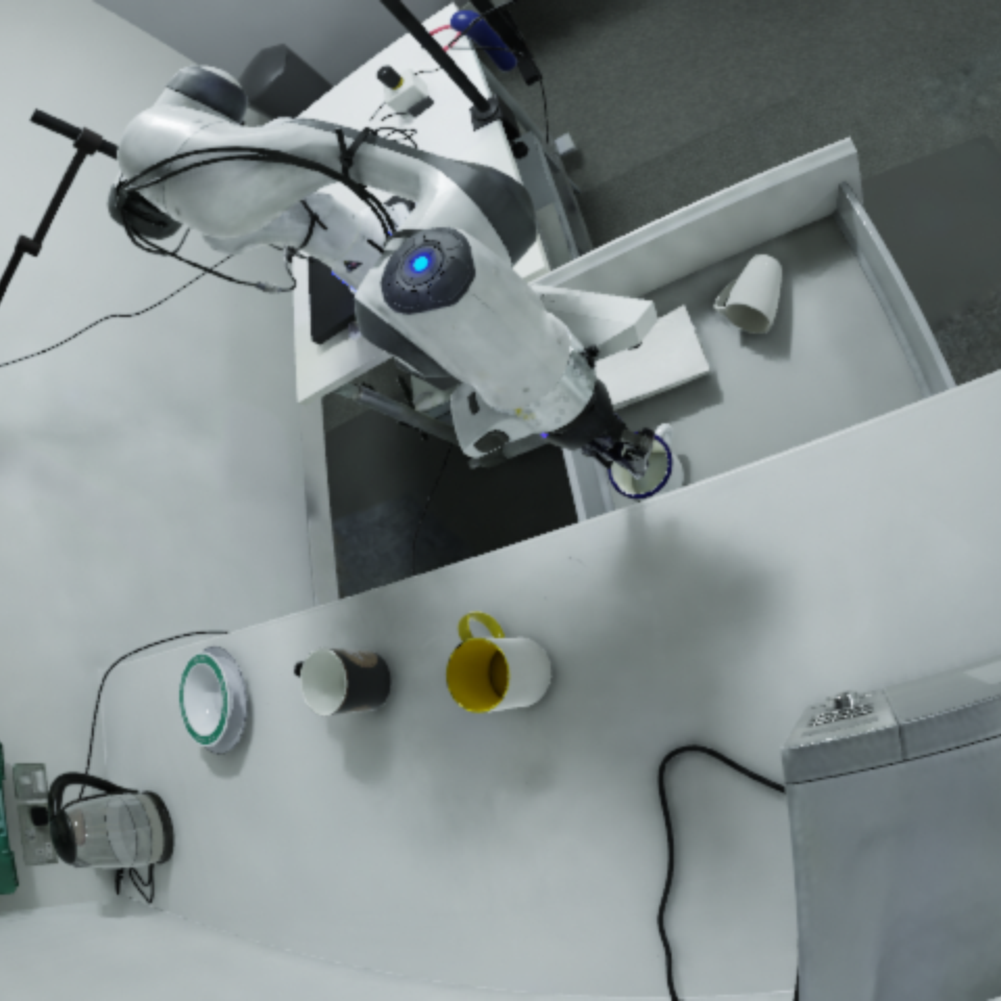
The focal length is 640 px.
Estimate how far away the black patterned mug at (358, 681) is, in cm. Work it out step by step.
Actual span ≈ 12.5 cm
Opposite edges: (300, 681), (391, 681)
Span in the image = 391 − 300 = 91 px
Distance = focal length × actual span / span in the image = 640 × 12.5 / 91 = 87.9 cm
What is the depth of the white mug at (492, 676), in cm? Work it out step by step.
Actual span ≈ 9.3 cm
Opposite edges: (474, 713), (511, 638)
Span in the image = √((511 − 474)² + (713 − 638)²) = 84 px
Distance = focal length × actual span / span in the image = 640 × 9.3 / 84 = 70.9 cm
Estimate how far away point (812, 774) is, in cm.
32.3
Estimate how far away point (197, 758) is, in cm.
109.1
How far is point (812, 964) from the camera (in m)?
0.285
